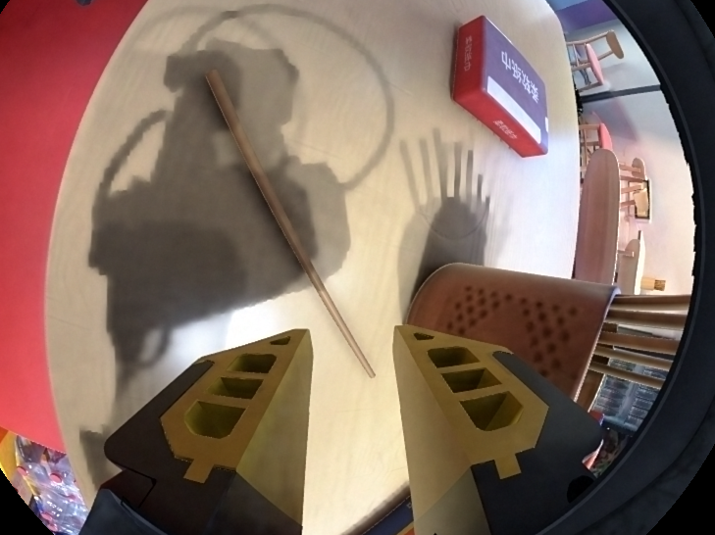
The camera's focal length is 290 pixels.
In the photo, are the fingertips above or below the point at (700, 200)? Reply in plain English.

The fingertips appear below the point at (700, 200) in the photo.

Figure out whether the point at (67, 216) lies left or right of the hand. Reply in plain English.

To line up with the point at (67, 216), the gripper must shift left.

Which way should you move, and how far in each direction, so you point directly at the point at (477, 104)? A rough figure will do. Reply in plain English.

The end effector points straight at the point at (477, 104) after shifting 11 cm right and 8 cm up.

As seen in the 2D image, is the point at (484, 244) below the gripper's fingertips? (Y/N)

N.

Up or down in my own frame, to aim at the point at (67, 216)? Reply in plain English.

Pointing the TCP at the point at (67, 216) means moving it in the image up.

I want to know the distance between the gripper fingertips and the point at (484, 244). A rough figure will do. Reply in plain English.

Distance from the fingertips to the point at (484, 244): 20 cm.

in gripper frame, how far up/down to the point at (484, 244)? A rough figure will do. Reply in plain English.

The gripper's vertical error to the point at (484, 244), expressed in its own frame, is 4 cm down.

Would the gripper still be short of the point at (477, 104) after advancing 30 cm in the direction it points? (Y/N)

N

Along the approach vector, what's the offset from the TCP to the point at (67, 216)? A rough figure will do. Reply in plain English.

Along where the gripper points, the separation between its tips and the point at (67, 216) is 3 cm.

